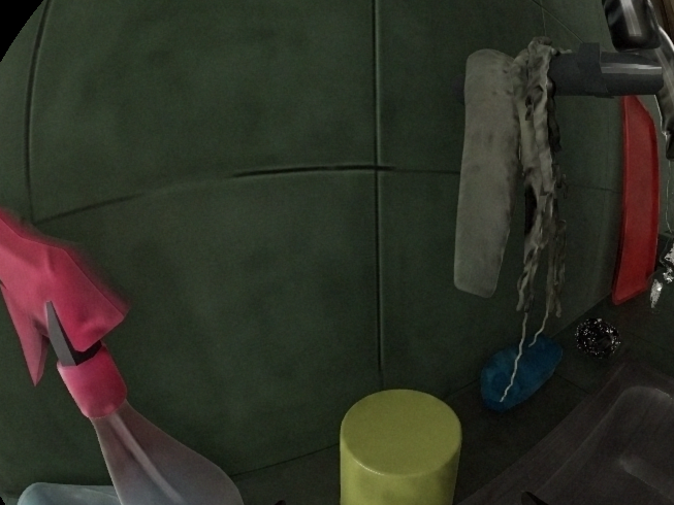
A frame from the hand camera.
Relative to my fingertips, how far to the side is the grey rag seen at (490, 114)?

Right 0.050 m

Relative to my fingertips, how far to the side is the black scourer seen at (588, 336)?

Right 0.257 m

Relative to the gripper, how far over to the left or right is pixel (496, 177)?

Right 0.052 m

Could you work out how far sideways the hand has to go to line up with the yellow-green cup seen at (394, 466)?

Left 0.004 m

Shift needed to aim at pixel (503, 118), excluding any forward motion?

Right 0.056 m, up 0.178 m

Say whether pixel (466, 142) is less than 0.4 m from the pincer tips.

Yes

How far does the hand have to reach forward to get level with the grey rag seen at (490, 114)?

Around 0.043 m

